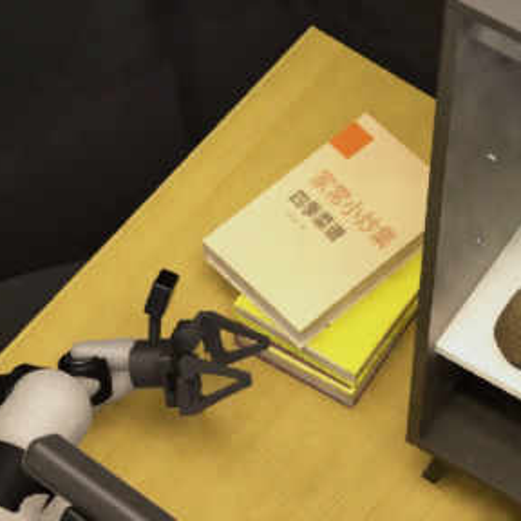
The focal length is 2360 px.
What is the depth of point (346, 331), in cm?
277.2
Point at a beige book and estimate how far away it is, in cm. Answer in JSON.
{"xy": [304, 286], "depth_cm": 275.5}
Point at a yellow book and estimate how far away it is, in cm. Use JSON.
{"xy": [350, 350], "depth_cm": 276.0}
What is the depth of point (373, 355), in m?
2.78
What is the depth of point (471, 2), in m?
1.93
